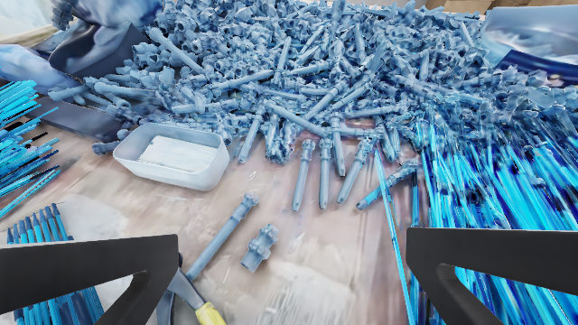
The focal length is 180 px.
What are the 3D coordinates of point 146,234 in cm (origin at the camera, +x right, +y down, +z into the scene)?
(-15.0, 7.6, 19.2)

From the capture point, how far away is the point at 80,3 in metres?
0.289

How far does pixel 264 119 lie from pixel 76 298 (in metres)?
0.251

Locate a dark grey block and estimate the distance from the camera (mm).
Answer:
[72, 121], 270 mm

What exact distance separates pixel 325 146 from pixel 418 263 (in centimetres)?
19.0

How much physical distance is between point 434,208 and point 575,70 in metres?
0.353

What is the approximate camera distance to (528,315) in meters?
0.108

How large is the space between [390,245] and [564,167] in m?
0.154

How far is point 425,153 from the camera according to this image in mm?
198

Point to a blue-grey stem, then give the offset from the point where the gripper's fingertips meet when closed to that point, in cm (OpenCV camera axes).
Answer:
(306, 147), offset (2.3, -5.3, 17.3)

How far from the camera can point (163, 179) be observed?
0.709 ft

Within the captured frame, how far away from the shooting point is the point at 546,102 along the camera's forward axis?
7.25 inches

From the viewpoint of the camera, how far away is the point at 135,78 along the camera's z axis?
0.314 m

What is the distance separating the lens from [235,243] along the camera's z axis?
0.612 ft

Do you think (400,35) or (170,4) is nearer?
(400,35)

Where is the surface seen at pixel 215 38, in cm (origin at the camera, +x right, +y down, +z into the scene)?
(-12.0, -20.3, 29.8)

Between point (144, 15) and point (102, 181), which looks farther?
point (144, 15)

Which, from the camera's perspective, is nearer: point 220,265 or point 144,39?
point 220,265

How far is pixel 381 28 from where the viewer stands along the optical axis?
0.339 meters

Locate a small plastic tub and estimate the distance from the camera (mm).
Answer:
(139,140), 238 mm
